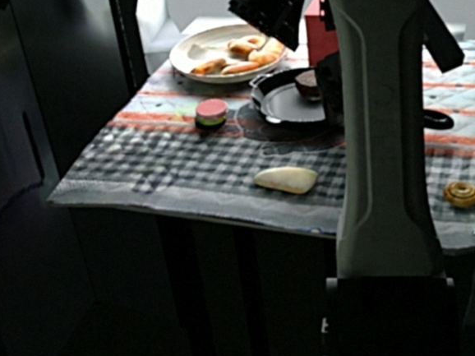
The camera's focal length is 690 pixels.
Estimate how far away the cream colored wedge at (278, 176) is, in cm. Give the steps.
Real span ≈ 6.8 cm
Edges: (258, 173), (314, 183)
Span in the image = √((314 - 258)² + (183 - 173)²) = 57 px
Depth = focal length × real span / span in the image = 690 × 6.8 / 57 = 82.3 cm
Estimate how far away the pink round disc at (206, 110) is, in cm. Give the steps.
Real span ≈ 4.5 cm
Edges: (195, 110), (228, 110)
Span in the image = 228 - 195 = 33 px
Depth = focal length × real span / span in the image = 690 × 4.5 / 33 = 94.1 cm
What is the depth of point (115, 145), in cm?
91.7
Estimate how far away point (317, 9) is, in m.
0.988
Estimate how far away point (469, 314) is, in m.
0.720
